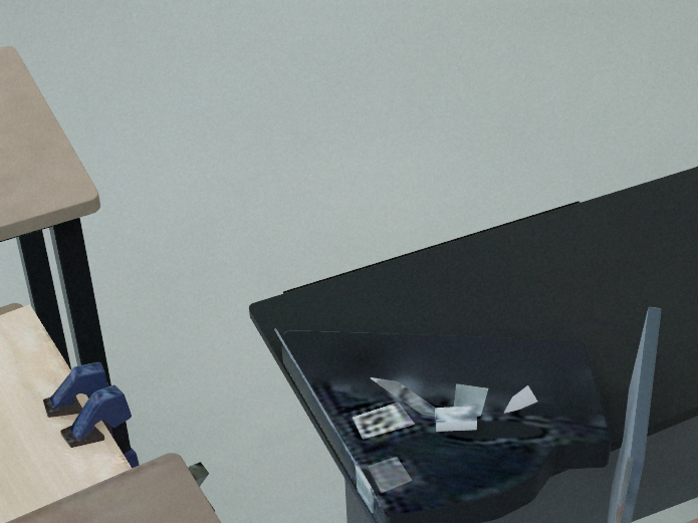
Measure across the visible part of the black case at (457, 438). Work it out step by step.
Physical span ≈ 31.0 cm
Edge pixels: (325, 433), (610, 444)
Apparent span = √((610 − 325)² + (444 − 433)²) = 285 px
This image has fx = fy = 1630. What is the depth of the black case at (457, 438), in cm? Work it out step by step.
Depth = focal length × physical span ÷ apparent span = 1630 × 31.0 ÷ 285 = 177.3 cm
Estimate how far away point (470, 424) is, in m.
1.75
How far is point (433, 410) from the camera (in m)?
1.79
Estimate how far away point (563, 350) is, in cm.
185.4
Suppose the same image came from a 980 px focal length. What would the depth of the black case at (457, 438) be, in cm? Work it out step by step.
Depth = focal length × physical span ÷ apparent span = 980 × 31.0 ÷ 285 = 106.6 cm
